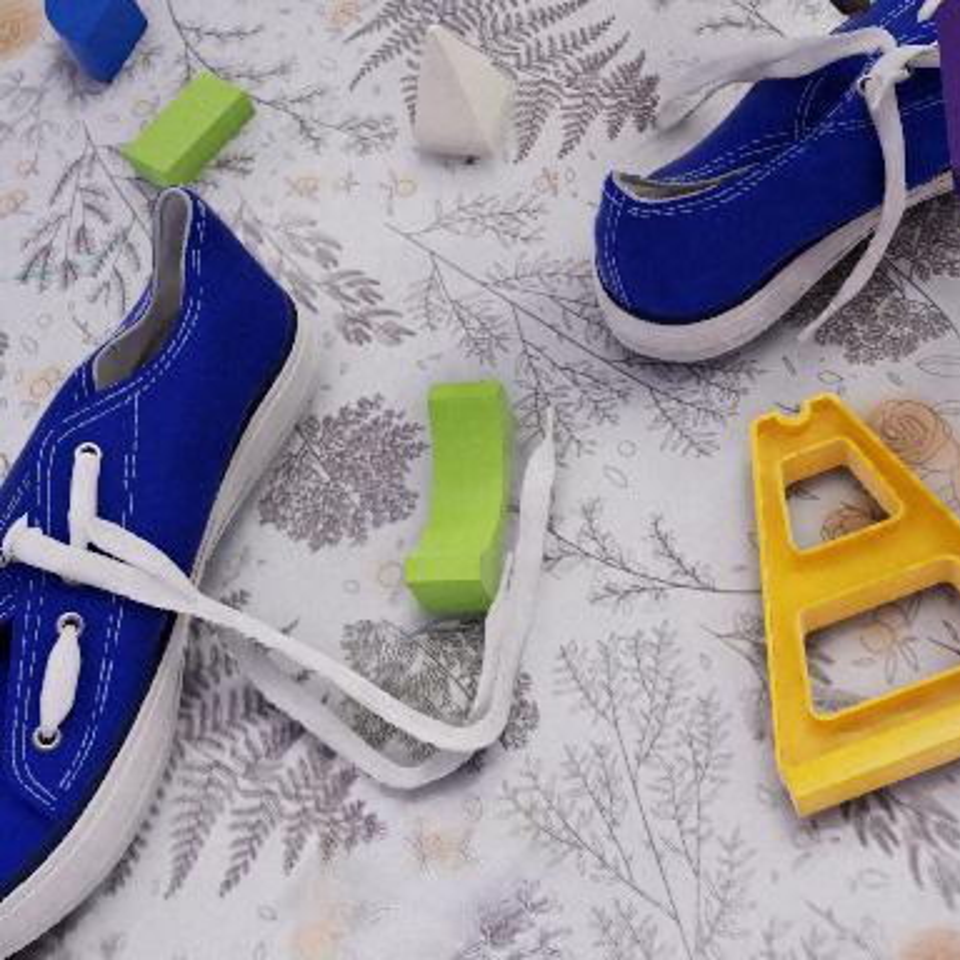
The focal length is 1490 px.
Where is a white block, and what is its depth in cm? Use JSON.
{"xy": [473, 126], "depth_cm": 57.8}
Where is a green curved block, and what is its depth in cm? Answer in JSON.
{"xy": [461, 428], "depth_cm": 50.7}
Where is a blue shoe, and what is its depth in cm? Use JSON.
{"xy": [846, 111], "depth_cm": 49.6}
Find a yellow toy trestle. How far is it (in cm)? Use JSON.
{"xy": [816, 588], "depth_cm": 46.6}
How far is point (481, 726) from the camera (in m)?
0.456
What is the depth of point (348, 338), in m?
0.557
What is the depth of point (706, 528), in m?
0.494
